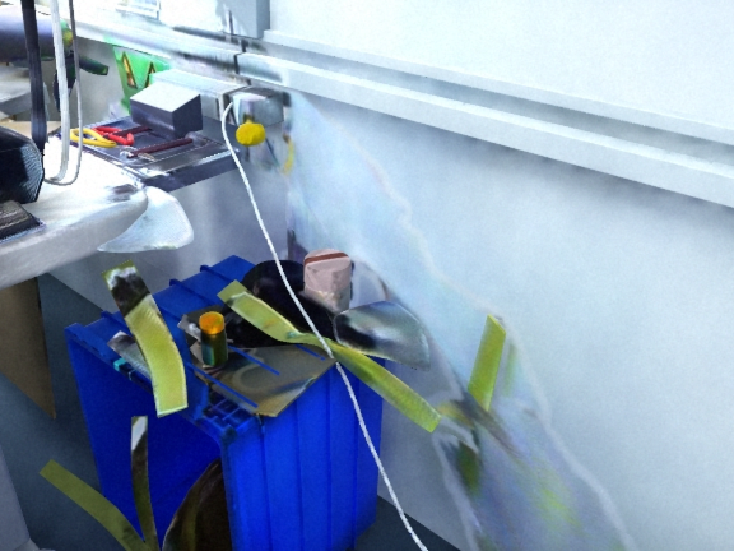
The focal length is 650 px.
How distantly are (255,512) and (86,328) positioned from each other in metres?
0.419

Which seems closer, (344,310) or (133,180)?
(133,180)

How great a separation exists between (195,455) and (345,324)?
24.34 inches

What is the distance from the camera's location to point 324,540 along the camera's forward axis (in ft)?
4.070

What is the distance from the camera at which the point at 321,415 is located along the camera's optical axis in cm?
107.5

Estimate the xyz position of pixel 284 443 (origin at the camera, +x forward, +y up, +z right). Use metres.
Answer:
(1.011, -0.262, -0.129)

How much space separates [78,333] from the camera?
1.072m

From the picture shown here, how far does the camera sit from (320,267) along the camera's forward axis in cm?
110.1

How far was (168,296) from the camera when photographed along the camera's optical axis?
1.202 meters

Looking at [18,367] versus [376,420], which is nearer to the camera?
[376,420]

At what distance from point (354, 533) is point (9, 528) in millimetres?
676

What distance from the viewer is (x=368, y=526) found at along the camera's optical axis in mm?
1390

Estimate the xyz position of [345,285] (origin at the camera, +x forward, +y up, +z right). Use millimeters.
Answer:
(1124, -17, -38)

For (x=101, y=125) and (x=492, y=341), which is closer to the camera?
(x=492, y=341)

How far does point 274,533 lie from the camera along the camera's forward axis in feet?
3.535

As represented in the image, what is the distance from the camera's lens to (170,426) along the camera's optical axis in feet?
4.522

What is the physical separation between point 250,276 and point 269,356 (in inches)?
6.77
